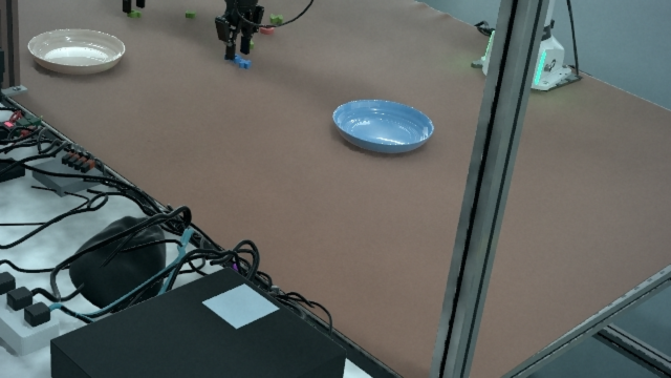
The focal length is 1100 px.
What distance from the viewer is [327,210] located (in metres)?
1.893

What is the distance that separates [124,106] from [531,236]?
836mm

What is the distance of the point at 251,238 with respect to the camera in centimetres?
178.6

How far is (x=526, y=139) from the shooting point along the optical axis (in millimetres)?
2234

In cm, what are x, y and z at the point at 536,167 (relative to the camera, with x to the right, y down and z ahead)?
(38.9, -4.2, 212.7)

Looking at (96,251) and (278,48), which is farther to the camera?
(278,48)

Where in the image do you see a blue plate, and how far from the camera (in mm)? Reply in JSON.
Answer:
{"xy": [367, 127], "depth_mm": 2183}

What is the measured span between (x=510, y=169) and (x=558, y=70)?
1265 millimetres

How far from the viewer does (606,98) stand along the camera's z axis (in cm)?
246.9

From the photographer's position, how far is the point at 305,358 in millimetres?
1436

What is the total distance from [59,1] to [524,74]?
5.391 feet

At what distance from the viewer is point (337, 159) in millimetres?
2065

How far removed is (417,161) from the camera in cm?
209.4

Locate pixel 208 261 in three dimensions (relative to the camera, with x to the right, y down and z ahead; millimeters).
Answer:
(-200, 115, 1724)

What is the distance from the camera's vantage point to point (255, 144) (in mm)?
2080

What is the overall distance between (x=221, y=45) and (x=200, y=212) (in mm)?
744

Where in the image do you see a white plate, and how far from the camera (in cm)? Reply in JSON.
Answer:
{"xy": [82, 43], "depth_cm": 239.4}

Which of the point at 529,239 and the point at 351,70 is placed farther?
the point at 351,70

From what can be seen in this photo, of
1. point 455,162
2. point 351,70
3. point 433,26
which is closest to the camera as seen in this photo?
point 455,162
